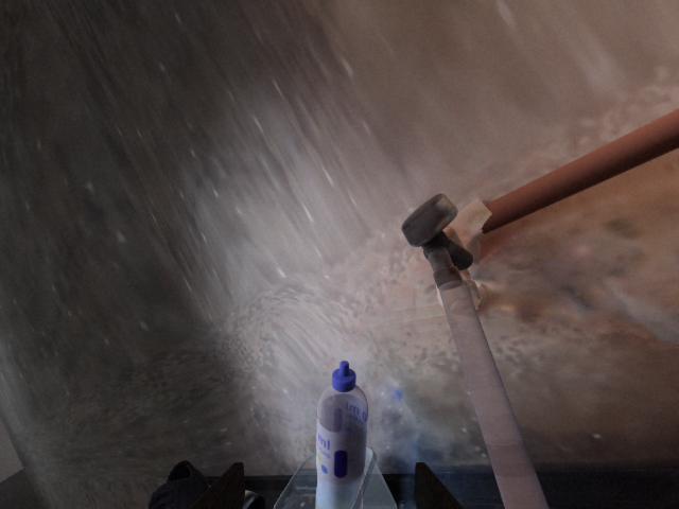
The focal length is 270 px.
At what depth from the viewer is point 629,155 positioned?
0.630ft

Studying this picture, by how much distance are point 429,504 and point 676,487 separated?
1.077ft

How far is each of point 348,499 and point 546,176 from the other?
0.397m

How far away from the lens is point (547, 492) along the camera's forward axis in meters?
0.279

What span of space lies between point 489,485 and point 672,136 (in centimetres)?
37.0

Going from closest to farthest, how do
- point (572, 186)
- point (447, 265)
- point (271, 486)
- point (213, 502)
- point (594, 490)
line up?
point (213, 502), point (447, 265), point (572, 186), point (594, 490), point (271, 486)

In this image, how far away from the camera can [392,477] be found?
14.84 inches

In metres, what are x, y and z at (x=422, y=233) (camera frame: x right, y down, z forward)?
(0.055, -0.014, 0.176)

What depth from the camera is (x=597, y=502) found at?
0.257 metres

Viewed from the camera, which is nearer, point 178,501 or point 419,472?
point 419,472

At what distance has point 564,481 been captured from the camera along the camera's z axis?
0.891 ft

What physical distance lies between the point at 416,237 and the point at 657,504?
1.078 ft

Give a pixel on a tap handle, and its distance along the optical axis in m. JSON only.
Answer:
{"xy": [425, 230], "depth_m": 0.175}

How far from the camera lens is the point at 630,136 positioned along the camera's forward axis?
194 mm

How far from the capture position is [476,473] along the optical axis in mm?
322

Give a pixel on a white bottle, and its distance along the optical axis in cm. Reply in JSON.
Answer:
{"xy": [345, 456], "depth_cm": 29.7}

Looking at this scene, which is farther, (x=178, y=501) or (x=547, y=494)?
(x=178, y=501)

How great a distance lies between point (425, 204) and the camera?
178 mm

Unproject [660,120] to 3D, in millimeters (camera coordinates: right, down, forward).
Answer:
(222, -93, 186)
